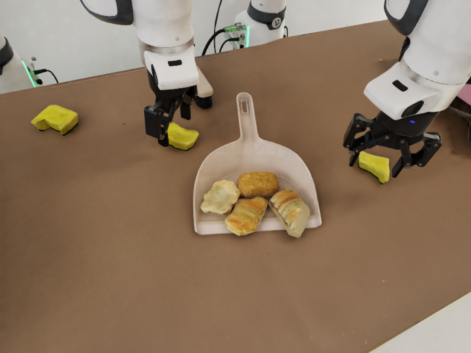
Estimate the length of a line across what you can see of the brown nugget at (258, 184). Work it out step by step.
True span: about 8.0 cm
Endpoints: (236, 184), (279, 184)
Apparent span = 279 - 236 = 43 px
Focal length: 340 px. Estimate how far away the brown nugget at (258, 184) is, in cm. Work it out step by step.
Depth = focal length * true span / apparent span = 340 * 8.0 / 43 = 63.3 cm
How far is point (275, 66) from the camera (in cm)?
93.5
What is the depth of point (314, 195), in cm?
62.8
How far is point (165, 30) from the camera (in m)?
0.49
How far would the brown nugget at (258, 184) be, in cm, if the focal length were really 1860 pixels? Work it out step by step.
Depth = focal length * true span / apparent span = 1860 * 8.0 / 43 = 346.0 cm
